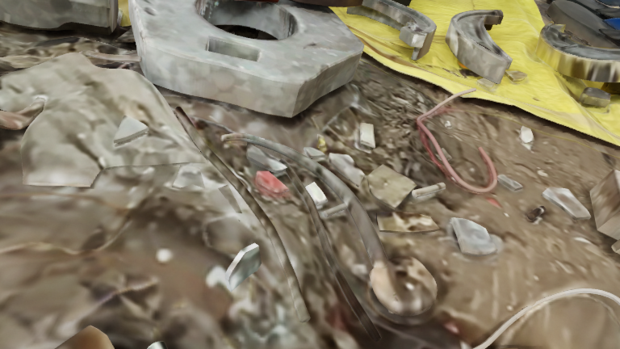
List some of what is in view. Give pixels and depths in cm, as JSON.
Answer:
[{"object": "dark grey curved bracket", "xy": [399, 18], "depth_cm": 43.4}, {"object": "pink chip", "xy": [274, 184], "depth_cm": 23.2}, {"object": "tan oval knob", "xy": [415, 286], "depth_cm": 19.9}]

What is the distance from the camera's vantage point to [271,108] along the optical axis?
0.817 feet

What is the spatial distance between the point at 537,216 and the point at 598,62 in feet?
0.79

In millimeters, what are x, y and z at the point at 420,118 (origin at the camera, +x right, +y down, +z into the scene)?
(91, -46, 329)

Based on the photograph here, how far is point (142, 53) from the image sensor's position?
0.24m

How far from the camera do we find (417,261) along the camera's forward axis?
21.1 cm

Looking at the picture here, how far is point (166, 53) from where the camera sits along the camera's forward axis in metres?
0.23

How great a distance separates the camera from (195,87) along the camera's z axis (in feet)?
0.79

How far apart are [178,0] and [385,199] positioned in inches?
7.83

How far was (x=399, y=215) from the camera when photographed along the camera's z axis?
240 millimetres

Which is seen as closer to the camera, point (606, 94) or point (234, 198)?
point (234, 198)

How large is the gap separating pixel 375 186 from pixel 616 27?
0.71 meters

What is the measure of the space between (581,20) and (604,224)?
1.922 ft

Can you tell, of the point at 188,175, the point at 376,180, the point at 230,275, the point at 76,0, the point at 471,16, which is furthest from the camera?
the point at 471,16

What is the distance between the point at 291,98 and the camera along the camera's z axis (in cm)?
24.5

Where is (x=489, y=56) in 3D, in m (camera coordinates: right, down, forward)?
(0.178, -0.116, 0.395)

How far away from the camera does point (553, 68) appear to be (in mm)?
443

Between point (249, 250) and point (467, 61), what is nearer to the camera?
point (249, 250)
